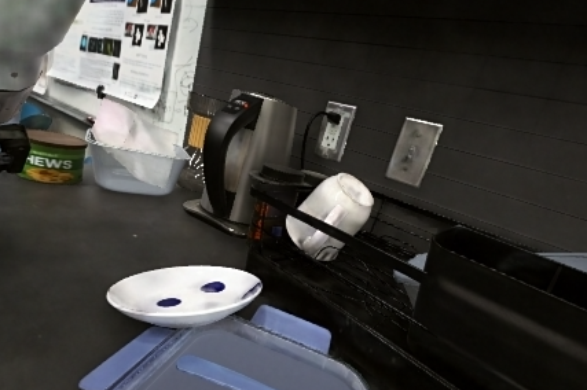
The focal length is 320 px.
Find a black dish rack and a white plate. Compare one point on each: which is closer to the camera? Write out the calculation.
Black dish rack: at (358, 327), depth ≈ 29.4 cm
White plate: at (191, 294), depth ≈ 32.8 cm
Compare the depths: 29.4 < 32.8
Closer to the camera: black dish rack
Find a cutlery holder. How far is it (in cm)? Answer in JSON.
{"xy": [501, 320], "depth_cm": 21.3}
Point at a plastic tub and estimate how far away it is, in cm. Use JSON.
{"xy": [127, 170], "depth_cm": 57.7}
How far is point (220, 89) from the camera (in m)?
0.822
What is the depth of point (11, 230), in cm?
38.4
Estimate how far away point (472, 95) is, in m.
0.507
